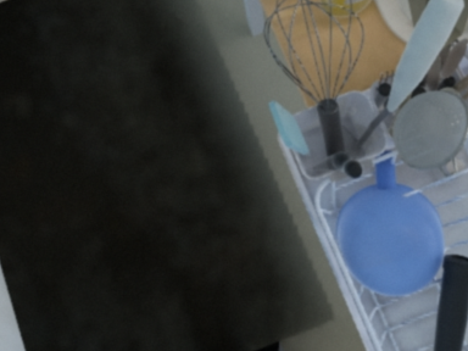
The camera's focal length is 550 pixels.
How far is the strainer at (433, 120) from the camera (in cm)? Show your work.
Physical span ≈ 7.9 cm
Endpoints: (418, 170), (443, 90)
Span in pixels = √((443 - 418)² + (170 - 90)²) = 84 px
Distance = focal length · physical span / span in pixels = 550 · 7.9 / 84 = 51.7 cm
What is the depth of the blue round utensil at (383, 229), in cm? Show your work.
Physical span ≈ 12.4 cm
Endpoints: (353, 195), (429, 282)
Span in pixels = √((429 - 353)² + (282 - 195)²) = 116 px
Distance = focal length · physical span / span in pixels = 550 · 12.4 / 116 = 58.8 cm
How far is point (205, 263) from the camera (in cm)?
158.1
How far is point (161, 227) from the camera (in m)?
1.614
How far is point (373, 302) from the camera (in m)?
0.667
